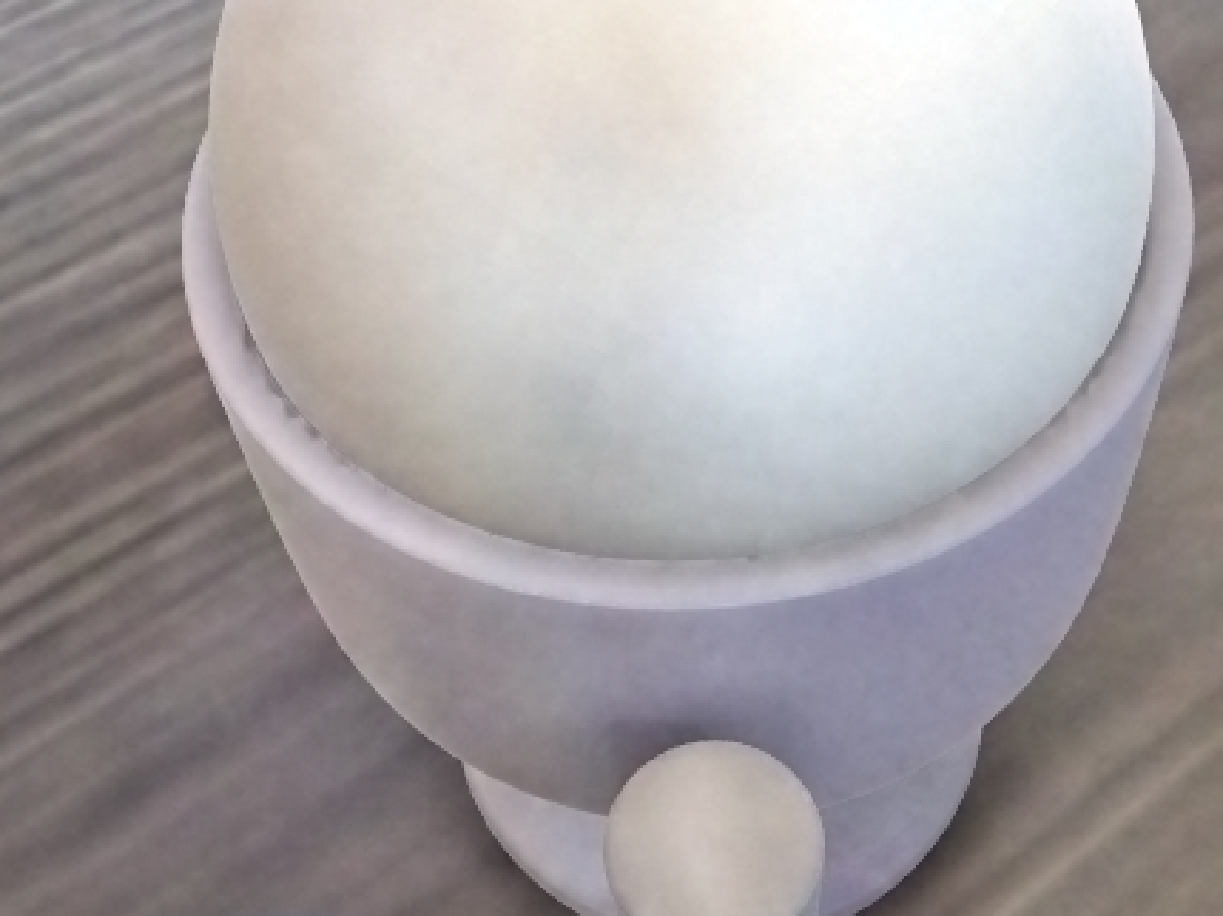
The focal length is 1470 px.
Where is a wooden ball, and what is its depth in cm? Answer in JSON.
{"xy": [712, 189], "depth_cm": 4.8}
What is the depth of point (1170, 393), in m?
0.132
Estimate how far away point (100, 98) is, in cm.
15.4
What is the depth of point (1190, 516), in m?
0.125
